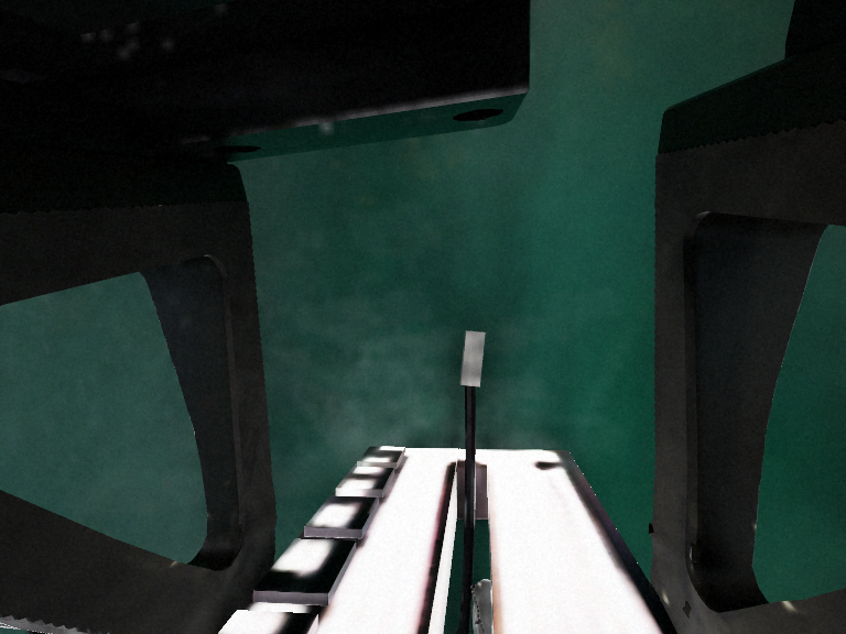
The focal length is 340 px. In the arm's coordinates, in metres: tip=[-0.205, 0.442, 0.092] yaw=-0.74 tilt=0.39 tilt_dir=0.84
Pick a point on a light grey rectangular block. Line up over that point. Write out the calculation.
Light grey rectangular block: pixel (470, 367)
Going straight down, the gripper lands at: (443, 526)
Error right in the image ≈ 0.007 m
Error up in the image ≈ 0.061 m
Image right, in the arm's axes = (cos(yaw), sin(yaw)) = (cos(-0.74), sin(-0.74)) = (0.738, -0.674)
Image up, in the arm's axes = (-sin(yaw), cos(yaw)) = (0.674, 0.738)
Move = error right × image right + error up × image up = 0.007 × (0.738, -0.674) + 0.061 × (0.674, 0.738) = (0.046, 0.040) m
Goal = tip + move = (-0.205, 0.442) + (0.046, 0.040) = (-0.159, 0.482) m
Length of the move = √(0.046² + 0.040²) = 0.061 m
Lined up before moving (within 0.02 m)? 0.061 ≥ 0.02, so no
